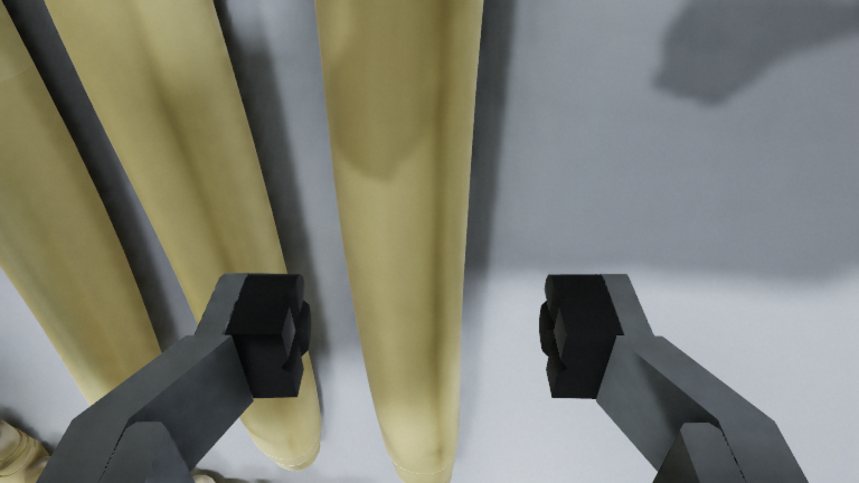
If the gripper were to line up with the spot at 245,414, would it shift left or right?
In the photo, the spot at 245,414 is found to the left of the gripper.

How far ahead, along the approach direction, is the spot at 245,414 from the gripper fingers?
In the gripper's forward direction, the gap from the tips to the spot at 245,414 measures 0.035 meters.

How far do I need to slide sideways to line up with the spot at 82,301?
Lining my fingers up with the spot at 82,301 takes a sideways move of 0.109 meters to the left.

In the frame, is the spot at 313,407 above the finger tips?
No.

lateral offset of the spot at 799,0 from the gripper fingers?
Measured sideways from the fingers, the position of the spot at 799,0 is 0.071 meters to the right.

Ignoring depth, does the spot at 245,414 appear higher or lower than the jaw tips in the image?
The spot at 245,414 is lower in the image.

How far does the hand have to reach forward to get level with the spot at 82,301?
The spot at 82,301 lies ahead of the gripper tips, along the gripper axis, by 0.044 meters.

